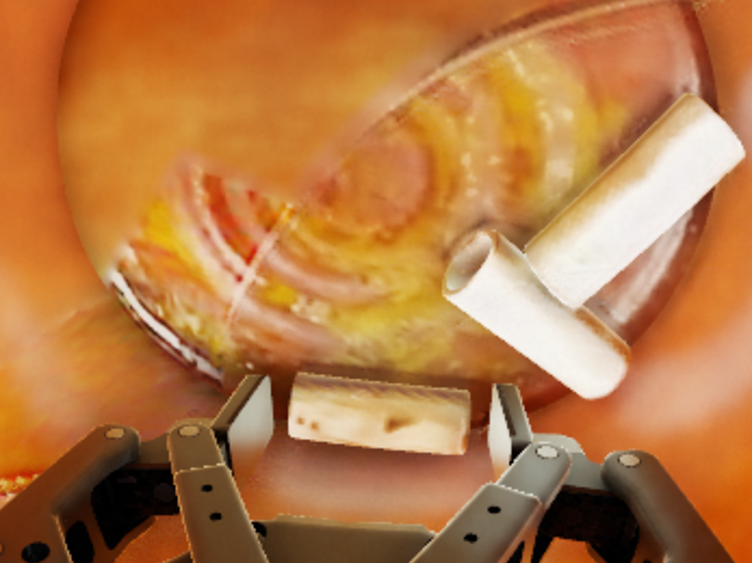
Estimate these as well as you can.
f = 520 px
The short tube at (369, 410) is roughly 2.1 centimeters across.
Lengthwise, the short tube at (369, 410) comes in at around 5.7 centimeters.
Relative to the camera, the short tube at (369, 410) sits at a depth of 15.7 centimeters.
